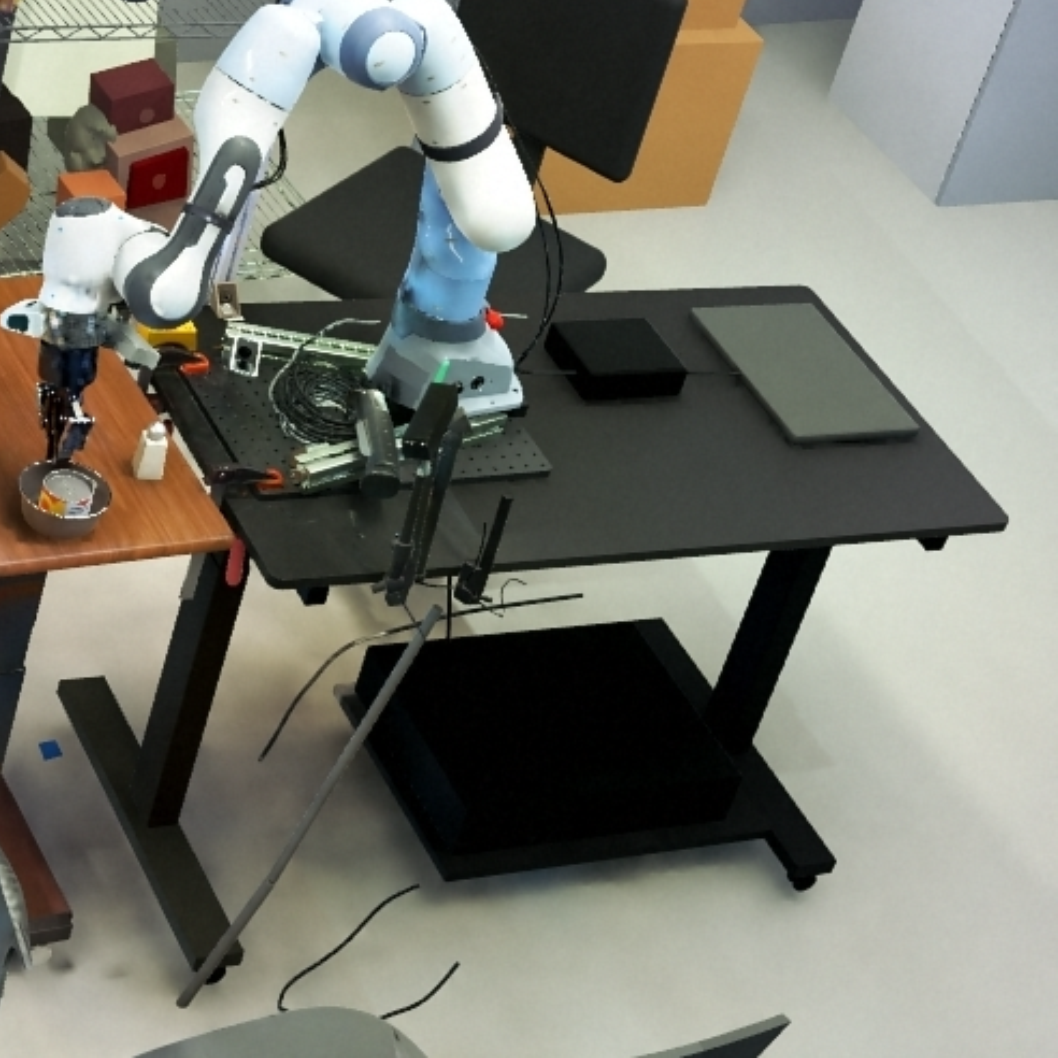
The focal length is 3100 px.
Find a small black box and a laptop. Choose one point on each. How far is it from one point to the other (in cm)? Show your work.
Small black box: pixel (628, 368), depth: about 449.7 cm
Laptop: pixel (781, 370), depth: about 466.1 cm
Difference across the image: about 24.3 cm
Depth difference = 466.1 - 449.7 = 16.4 cm
Straight-line distance = sqrt(difference across the image^2 + depth difference^2) = sqrt(24.3^2 + 16.4^2) = 29.3 cm
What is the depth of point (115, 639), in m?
5.050
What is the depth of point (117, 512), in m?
3.991
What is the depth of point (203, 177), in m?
3.803
